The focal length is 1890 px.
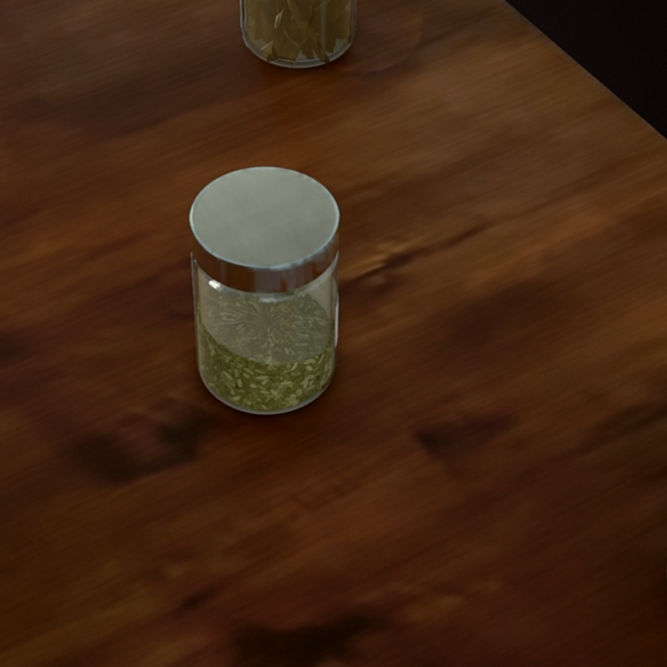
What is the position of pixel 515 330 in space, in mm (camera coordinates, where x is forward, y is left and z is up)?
(1074, -104, 2)

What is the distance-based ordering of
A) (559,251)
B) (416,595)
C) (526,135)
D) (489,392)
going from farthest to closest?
1. (526,135)
2. (559,251)
3. (489,392)
4. (416,595)

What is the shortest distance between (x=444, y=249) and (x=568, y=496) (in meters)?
0.196

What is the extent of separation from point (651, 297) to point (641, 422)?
0.098 meters

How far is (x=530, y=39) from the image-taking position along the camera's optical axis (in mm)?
1263

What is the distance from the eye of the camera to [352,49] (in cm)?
125.3

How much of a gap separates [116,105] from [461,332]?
291 millimetres

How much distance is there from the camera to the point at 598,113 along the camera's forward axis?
3.970 feet

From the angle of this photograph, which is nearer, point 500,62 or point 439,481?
point 439,481

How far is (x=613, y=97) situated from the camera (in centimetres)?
122.1

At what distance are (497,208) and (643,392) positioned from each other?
0.166 m

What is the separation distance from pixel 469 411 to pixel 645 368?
106mm

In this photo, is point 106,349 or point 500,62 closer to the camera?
point 106,349

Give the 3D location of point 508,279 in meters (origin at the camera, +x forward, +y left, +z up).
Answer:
(1.103, -0.102, 0.031)

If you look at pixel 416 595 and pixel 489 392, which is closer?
pixel 416 595

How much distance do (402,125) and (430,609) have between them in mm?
374

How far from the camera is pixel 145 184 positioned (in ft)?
3.795

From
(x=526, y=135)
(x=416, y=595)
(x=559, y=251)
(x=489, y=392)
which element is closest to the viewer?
(x=416, y=595)

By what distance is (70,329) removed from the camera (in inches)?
42.13

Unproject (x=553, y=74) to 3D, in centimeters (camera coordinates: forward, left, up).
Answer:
(123.7, -14.4, 17.0)

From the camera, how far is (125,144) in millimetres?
1183

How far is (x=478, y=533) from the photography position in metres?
0.973

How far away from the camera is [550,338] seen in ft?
3.511
